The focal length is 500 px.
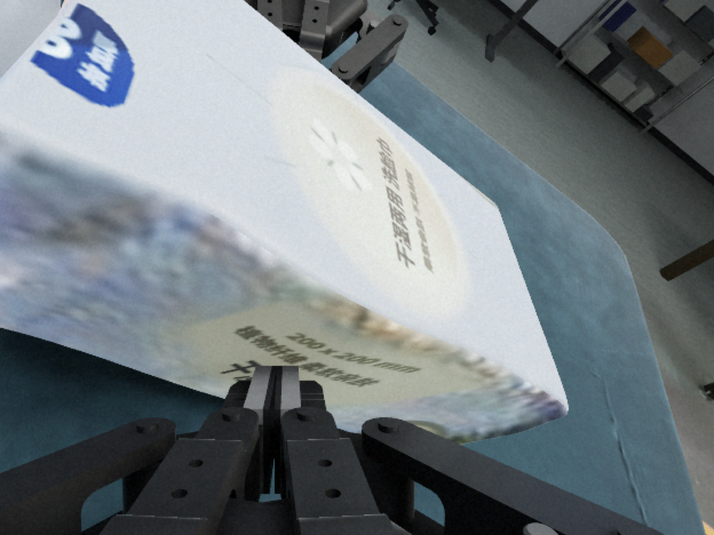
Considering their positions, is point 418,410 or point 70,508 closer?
point 70,508

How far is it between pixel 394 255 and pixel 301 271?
38mm

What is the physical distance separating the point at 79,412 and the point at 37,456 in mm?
20

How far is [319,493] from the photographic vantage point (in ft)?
0.255

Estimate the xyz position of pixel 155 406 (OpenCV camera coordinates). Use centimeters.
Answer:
(-8.3, 5.6, 19.6)

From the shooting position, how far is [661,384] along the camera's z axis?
19.19 inches

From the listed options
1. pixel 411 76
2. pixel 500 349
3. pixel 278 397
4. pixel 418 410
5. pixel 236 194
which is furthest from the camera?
pixel 411 76

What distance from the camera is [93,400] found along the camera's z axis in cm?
18.2

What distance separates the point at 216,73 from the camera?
12.2 cm

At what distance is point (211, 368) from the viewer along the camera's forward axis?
6.34 inches

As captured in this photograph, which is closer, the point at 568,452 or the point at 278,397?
the point at 278,397

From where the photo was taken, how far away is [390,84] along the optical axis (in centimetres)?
54.0

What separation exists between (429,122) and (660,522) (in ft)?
1.273

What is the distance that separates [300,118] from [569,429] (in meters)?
0.309

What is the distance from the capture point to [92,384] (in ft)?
0.607

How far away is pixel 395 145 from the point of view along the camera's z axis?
0.188 metres

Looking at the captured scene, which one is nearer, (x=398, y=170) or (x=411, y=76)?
(x=398, y=170)

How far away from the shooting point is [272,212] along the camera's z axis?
0.115m

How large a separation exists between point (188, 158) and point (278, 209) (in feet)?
0.081

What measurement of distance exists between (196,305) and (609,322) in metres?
0.465

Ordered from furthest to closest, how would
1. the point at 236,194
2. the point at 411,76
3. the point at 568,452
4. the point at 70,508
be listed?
the point at 411,76 → the point at 568,452 → the point at 236,194 → the point at 70,508

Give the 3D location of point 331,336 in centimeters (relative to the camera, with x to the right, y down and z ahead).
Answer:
(-0.8, 1.9, 14.2)

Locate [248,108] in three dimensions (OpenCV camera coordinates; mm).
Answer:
(-29, -42, 126)
